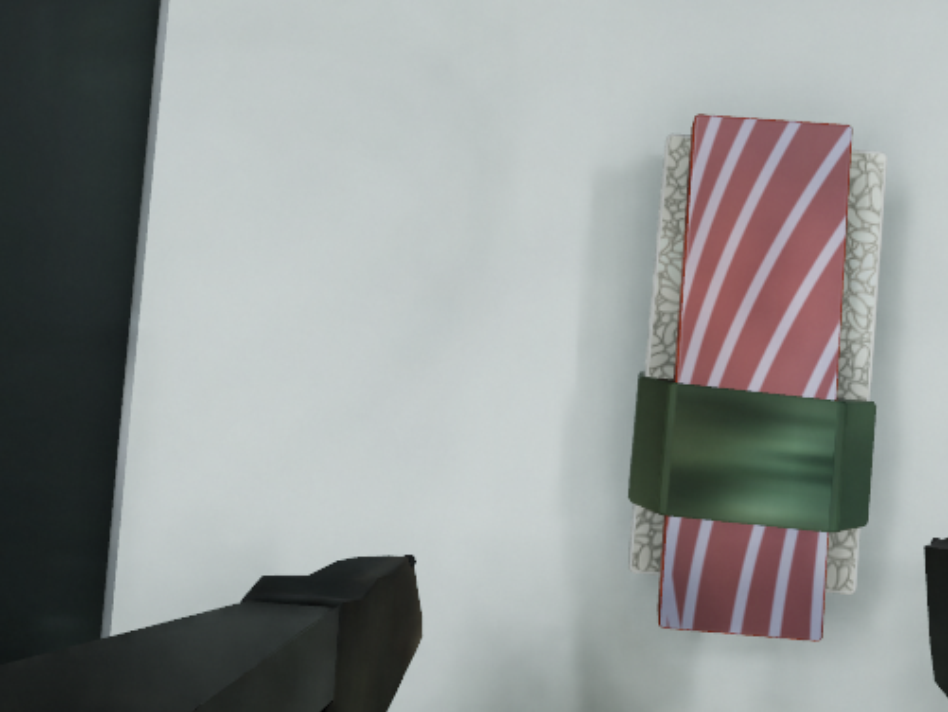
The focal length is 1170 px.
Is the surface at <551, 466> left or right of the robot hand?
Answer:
left
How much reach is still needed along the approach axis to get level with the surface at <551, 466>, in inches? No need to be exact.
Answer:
2
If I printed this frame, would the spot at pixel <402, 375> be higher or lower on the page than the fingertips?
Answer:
higher
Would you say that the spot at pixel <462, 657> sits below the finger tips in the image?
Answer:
yes
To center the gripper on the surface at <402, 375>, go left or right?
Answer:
left
